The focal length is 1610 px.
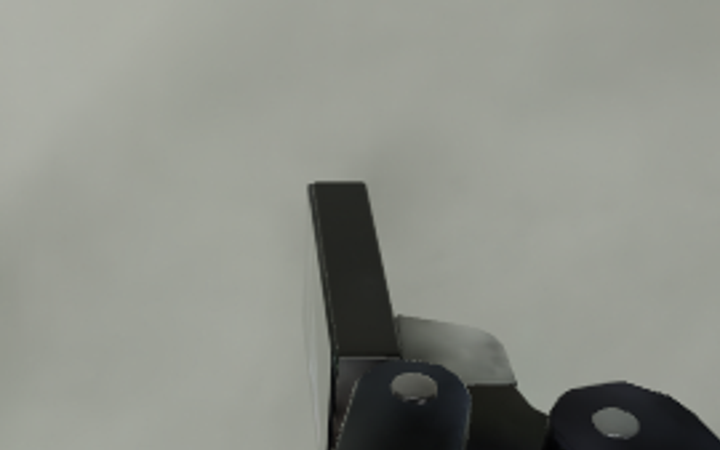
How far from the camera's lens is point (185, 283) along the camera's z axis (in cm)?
25.2

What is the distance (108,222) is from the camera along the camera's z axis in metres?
0.244

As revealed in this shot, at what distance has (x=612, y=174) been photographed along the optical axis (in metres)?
0.249

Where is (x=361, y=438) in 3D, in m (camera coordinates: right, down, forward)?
(0.000, 0.020, 0.151)

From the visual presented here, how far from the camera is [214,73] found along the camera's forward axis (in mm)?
232

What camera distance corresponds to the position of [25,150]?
0.236 m

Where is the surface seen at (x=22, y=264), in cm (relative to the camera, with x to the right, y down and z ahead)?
(-5.2, 0.6, 24.7)

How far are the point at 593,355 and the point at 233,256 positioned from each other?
0.204ft

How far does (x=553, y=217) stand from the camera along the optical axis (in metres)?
0.252

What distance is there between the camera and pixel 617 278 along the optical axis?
260mm

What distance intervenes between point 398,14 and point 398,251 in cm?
4.1

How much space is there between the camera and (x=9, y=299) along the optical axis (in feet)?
0.820

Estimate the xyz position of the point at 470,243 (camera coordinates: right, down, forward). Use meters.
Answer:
(0.017, 0.003, 0.253)

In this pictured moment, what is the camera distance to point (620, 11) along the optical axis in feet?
0.767
